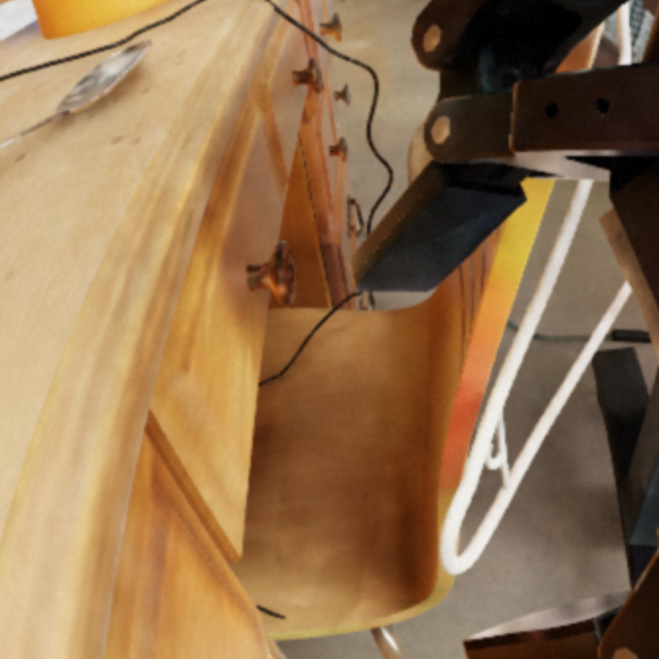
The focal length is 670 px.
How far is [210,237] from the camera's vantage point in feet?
0.911

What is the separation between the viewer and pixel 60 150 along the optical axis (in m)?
0.261

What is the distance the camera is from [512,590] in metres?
0.814

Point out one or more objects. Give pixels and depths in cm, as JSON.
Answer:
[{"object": "white coat hanger", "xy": [446, 547], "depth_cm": 24.6}]

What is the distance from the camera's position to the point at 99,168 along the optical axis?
0.777 ft

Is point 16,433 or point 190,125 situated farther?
point 190,125

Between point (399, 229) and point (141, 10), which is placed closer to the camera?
point (399, 229)

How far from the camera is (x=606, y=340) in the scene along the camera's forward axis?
1125 mm

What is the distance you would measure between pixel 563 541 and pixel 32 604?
86.8cm

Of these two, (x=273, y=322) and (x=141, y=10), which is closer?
(x=141, y=10)

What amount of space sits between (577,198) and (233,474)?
0.619ft

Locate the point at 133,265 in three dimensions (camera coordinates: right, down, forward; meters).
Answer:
(-0.056, -0.020, 0.188)

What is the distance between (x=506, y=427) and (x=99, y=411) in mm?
943

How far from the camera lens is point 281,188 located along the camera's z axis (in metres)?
0.465

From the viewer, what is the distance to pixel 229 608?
8.86 inches

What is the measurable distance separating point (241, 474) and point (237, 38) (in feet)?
0.755

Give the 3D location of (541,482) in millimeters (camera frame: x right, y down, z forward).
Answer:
(311, 221, 934)

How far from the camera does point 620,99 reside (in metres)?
0.077
